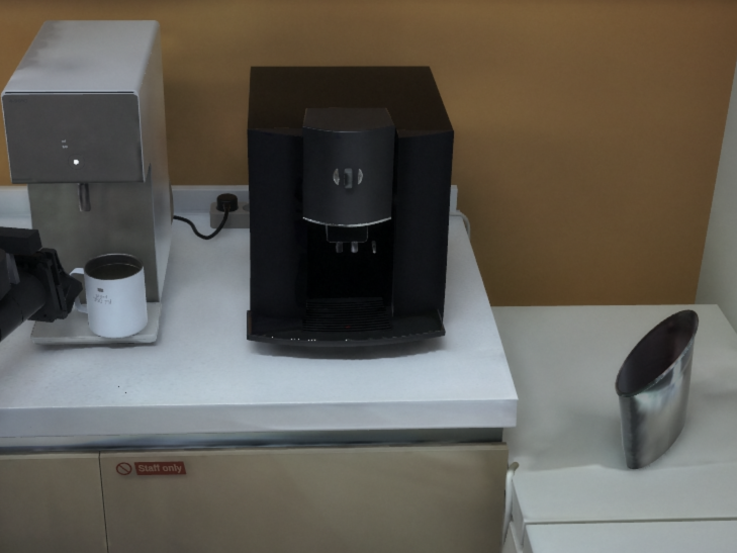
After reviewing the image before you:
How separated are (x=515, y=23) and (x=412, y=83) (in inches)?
12.17

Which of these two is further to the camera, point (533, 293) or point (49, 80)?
point (533, 293)

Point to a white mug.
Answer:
[111, 278]

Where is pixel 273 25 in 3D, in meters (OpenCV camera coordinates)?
(-0.159, -0.420, 2.015)

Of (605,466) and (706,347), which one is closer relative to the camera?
(605,466)

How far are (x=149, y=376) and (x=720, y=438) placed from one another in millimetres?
849

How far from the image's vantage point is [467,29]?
2.040 metres

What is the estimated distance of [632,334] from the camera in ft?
6.804

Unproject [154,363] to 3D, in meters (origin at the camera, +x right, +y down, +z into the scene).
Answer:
(-0.303, 0.123, 1.706)

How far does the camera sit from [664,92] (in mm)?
2117

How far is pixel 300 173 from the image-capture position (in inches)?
64.41

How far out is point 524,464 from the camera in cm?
173.1

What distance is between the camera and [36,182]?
1618 millimetres

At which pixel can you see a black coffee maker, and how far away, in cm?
[339, 204], 163.7 cm

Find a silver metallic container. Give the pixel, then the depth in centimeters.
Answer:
(663,363), 182.4 centimeters

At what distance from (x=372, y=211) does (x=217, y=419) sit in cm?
35.2

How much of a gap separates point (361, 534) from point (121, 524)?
0.344 m

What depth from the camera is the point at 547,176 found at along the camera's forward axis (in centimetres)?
217.8

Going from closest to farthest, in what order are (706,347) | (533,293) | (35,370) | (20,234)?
(20,234), (35,370), (706,347), (533,293)

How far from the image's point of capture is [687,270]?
2.290m
